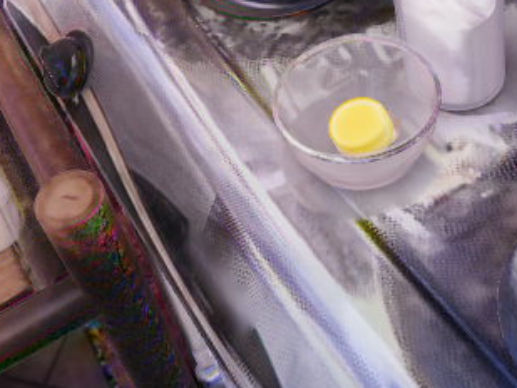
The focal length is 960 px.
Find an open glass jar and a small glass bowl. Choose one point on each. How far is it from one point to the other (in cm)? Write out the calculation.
Open glass jar: at (470, 69), depth ≈ 49.4 cm
Small glass bowl: at (383, 81), depth ≈ 52.5 cm
Difference in the image plane ≈ 3.9 cm
Depth difference = 52.5 - 49.4 = 3.1 cm
Straight-line distance = √(difference in the image plane² + depth difference²) = √(3.9² + 3.1²) = 5.0 cm
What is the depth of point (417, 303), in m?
0.454
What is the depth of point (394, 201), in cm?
49.2
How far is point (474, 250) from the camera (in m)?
0.463
